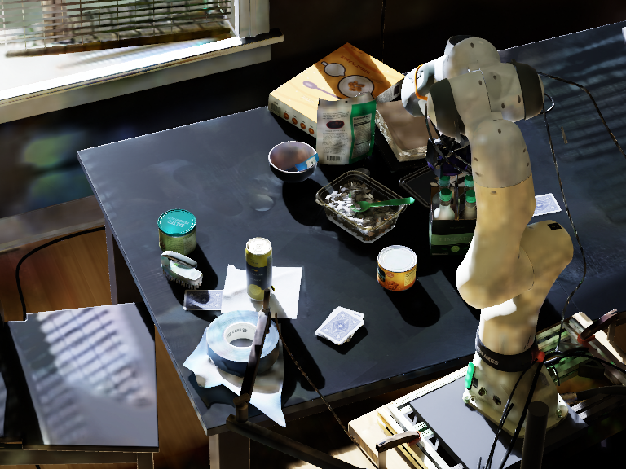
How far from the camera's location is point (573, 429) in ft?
12.46

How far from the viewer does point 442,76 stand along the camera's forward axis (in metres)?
3.75

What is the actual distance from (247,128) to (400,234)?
0.52m

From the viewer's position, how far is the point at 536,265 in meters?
3.62

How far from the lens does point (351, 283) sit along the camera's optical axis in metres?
4.24

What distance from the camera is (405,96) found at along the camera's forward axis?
12.992 feet

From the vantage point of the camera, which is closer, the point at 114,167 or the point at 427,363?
the point at 427,363

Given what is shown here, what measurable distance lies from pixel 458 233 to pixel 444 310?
0.19 m

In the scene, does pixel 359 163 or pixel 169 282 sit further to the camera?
pixel 359 163

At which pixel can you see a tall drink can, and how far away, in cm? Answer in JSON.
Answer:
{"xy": [262, 273], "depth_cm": 413.4}

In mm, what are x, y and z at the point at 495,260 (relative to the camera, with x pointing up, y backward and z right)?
(-48, -3578, 341)

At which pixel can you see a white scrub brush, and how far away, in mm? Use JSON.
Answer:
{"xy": [184, 271], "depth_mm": 4223}

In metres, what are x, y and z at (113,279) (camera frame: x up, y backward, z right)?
(-0.112, -4.751, -0.495)

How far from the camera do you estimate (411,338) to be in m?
4.12

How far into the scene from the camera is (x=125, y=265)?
469.9 cm

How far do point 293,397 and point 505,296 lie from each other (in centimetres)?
59.9

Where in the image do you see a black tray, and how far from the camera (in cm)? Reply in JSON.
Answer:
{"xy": [410, 164], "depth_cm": 448.5}

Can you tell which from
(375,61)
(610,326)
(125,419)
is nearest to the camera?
(610,326)

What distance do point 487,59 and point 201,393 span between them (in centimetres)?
94.8

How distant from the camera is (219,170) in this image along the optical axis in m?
4.52
